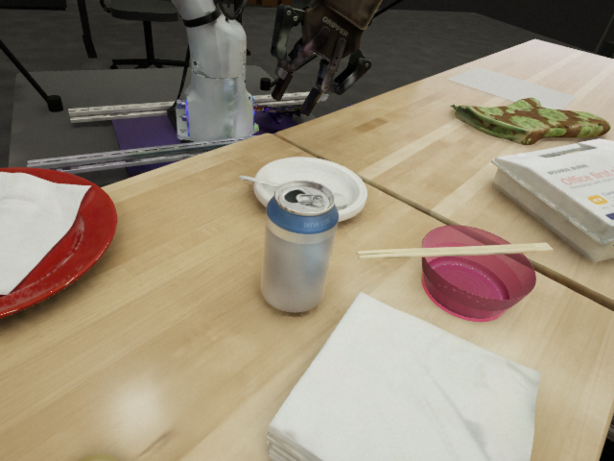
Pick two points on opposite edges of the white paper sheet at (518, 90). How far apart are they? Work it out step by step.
True span ≈ 27.7 cm
Edge pixels: (461, 73), (565, 105)
Span in the image = √((565 - 461)² + (105 - 73)²) = 109 px
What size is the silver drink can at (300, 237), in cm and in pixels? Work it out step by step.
True span ≈ 12.8 cm
Edge pixels: (295, 312), (304, 179)
Span in the image = √((304 - 295)² + (312 - 179)²) = 133 px
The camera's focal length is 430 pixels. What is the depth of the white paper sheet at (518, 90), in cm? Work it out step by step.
Distance = focal length · true span / span in the image = 430 · 27.7 / 109 = 109.3 cm
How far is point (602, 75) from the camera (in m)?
1.374
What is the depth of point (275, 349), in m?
0.391
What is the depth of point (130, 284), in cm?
43.3
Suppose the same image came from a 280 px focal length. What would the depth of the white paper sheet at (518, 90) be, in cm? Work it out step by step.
Distance = focal length · true span / span in the image = 280 · 27.7 / 109 = 71.2 cm
